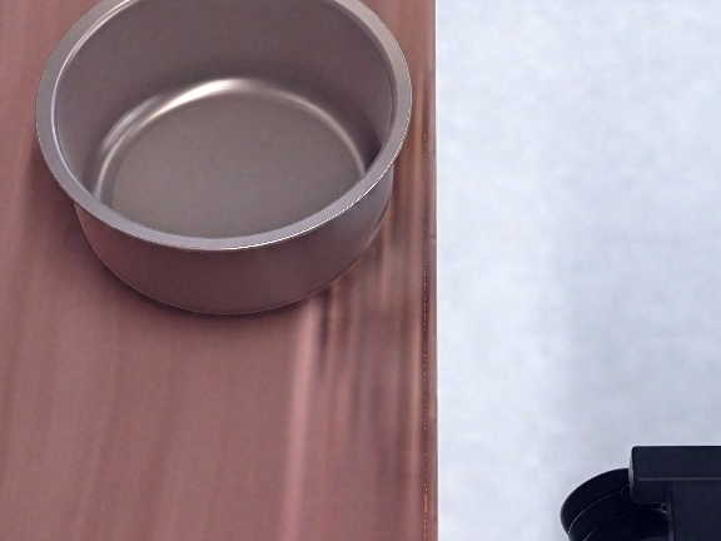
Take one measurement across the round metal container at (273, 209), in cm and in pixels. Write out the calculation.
Actual span ≈ 11.7 cm
Opposite edges: (42, 157), (396, 157)
Span in the image = 396 − 42 = 354 px
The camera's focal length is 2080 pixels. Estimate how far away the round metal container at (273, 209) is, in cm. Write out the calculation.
Distance from the camera = focal length × actual span ÷ span in the image = 2080 × 11.7 ÷ 354 = 68.7 cm
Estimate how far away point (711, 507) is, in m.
1.444
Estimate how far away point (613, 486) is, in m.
1.493
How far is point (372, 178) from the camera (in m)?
0.684
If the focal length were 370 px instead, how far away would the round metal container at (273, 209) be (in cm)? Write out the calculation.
Distance from the camera = focal length × actual span ÷ span in the image = 370 × 11.7 ÷ 354 = 12.2 cm
